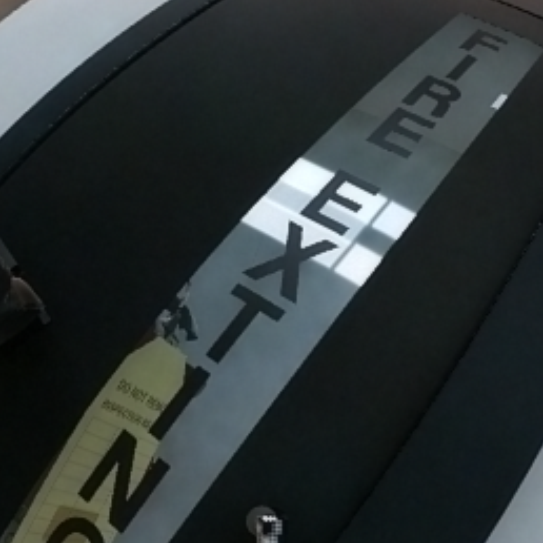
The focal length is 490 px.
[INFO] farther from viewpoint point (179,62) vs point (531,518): point (179,62)
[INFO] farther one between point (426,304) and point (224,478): point (426,304)
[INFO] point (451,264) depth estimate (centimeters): 16.2
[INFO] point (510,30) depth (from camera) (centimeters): 23.7
